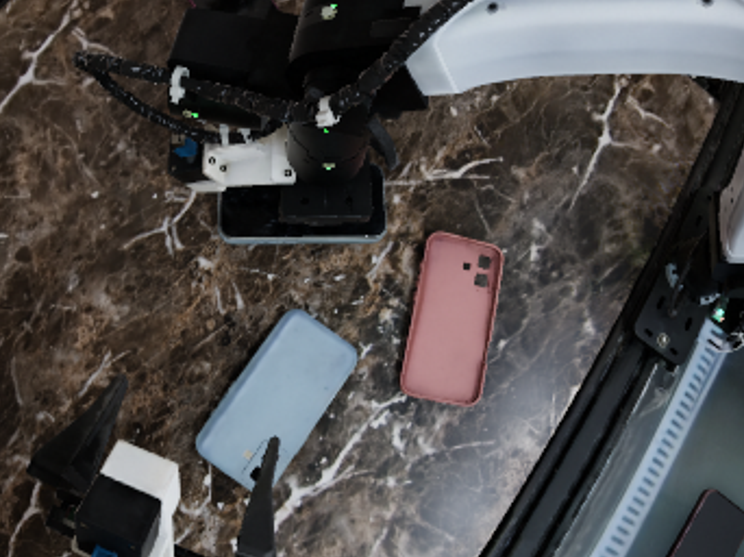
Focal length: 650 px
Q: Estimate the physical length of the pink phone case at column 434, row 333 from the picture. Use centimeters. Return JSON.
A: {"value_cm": 15.2}
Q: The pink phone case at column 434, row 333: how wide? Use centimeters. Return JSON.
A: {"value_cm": 7.5}
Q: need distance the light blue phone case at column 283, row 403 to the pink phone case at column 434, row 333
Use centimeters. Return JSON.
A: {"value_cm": 14.5}
